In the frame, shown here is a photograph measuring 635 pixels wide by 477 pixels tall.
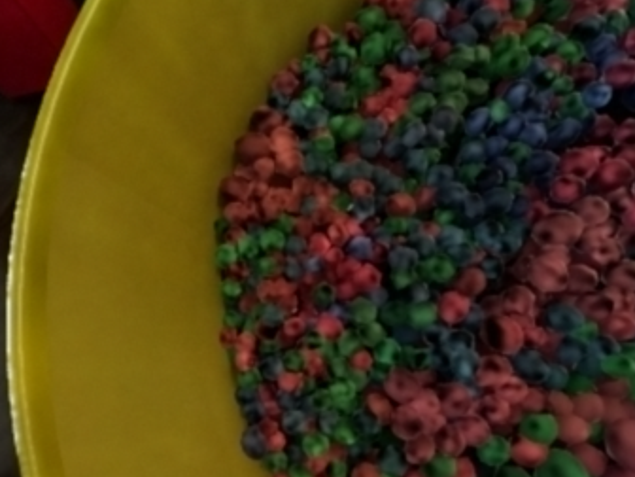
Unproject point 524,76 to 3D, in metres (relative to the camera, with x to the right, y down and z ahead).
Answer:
(0.037, -0.028, 0.088)

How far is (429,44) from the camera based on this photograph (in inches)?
3.59

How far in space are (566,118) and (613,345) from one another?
43 mm

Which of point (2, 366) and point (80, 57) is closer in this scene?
point (80, 57)

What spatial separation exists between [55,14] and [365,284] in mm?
136

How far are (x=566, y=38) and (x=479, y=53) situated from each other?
16 mm

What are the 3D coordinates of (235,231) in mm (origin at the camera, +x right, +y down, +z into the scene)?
(-19, 0, 80)

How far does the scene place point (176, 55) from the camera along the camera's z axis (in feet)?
0.233

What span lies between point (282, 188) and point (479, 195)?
3.8cm

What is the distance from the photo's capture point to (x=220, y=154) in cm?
8.4

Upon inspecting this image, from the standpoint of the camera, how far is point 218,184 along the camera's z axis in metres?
0.084

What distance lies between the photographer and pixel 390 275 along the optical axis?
0.077m

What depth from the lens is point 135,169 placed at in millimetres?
64

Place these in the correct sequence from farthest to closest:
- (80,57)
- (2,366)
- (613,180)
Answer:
(2,366)
(613,180)
(80,57)

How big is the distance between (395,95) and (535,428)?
6.7 cm

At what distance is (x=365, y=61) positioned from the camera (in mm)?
93

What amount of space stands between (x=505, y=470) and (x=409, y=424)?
17 mm

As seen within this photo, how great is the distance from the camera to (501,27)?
91 millimetres

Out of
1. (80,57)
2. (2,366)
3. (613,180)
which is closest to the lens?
(80,57)

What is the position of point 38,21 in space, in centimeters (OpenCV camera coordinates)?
(-8.6, -6.2, 11.8)

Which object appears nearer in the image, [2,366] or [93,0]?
[93,0]

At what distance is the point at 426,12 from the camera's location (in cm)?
9.1
